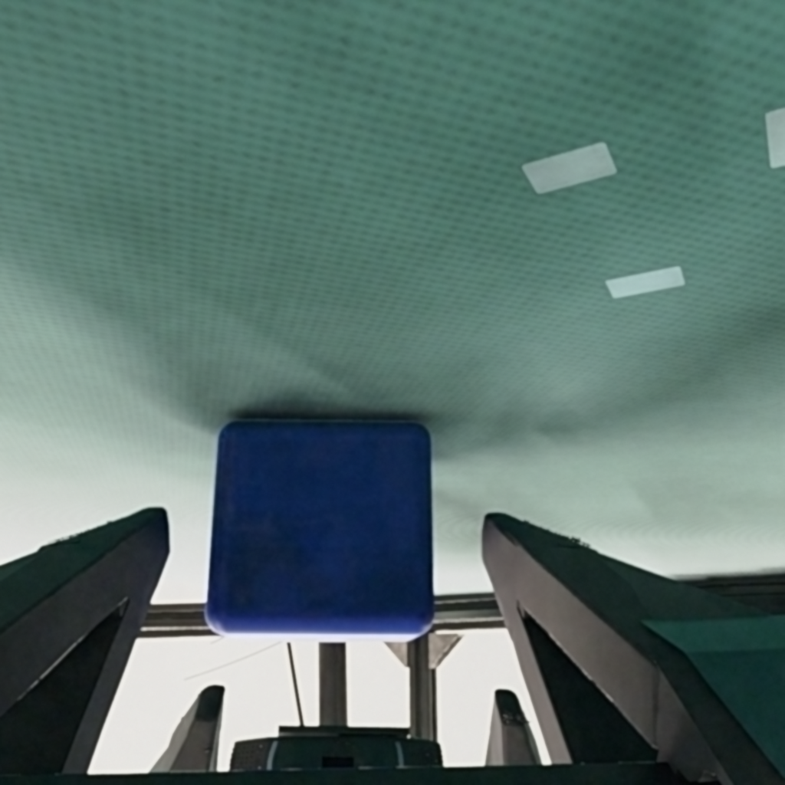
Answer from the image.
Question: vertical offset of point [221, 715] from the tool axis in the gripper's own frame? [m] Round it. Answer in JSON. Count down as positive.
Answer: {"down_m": 0.06}

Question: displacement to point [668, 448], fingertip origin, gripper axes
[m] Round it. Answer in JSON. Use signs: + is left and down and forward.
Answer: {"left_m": -0.07, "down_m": -0.01, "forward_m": 0.01}

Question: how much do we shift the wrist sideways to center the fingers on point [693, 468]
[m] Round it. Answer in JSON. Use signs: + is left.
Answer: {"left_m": -0.09}

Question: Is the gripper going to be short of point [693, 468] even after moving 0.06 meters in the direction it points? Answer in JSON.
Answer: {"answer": false}

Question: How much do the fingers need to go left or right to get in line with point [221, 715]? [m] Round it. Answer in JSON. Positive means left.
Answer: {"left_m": 0.03}

